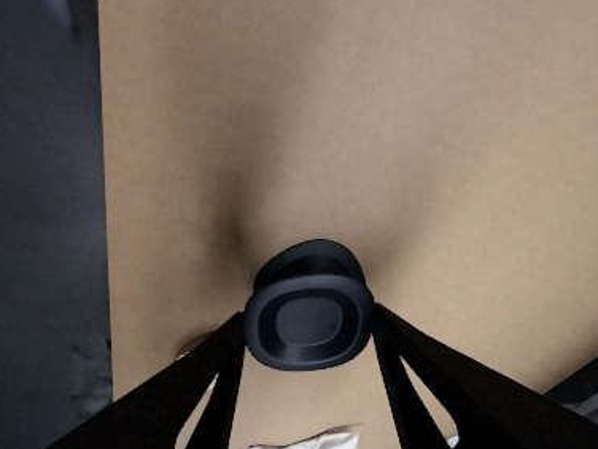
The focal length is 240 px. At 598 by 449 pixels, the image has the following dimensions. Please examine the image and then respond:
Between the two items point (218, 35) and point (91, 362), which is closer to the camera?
point (218, 35)

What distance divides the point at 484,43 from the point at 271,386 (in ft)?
0.708

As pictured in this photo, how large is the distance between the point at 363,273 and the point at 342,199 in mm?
43

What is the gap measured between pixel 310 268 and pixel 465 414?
3.15 inches

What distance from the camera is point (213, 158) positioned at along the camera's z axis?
104mm

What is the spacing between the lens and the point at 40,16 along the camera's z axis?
0.093 m

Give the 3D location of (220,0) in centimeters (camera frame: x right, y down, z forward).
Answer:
(-2.4, -6.9, 8.7)

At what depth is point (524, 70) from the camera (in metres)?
0.093

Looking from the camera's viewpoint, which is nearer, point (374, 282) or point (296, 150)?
point (296, 150)

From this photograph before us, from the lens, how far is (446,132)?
0.100 meters

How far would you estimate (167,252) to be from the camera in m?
0.120

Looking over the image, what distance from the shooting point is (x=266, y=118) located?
99 millimetres

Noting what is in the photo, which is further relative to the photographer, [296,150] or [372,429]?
[372,429]

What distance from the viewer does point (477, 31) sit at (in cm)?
8.9

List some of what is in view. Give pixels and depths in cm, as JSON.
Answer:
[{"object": "rounded disc", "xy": [299, 303], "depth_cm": 10.6}]

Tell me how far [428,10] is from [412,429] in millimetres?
142

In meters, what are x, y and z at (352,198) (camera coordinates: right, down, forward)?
(0.025, -0.010, 0.110)

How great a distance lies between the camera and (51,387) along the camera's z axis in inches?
6.56
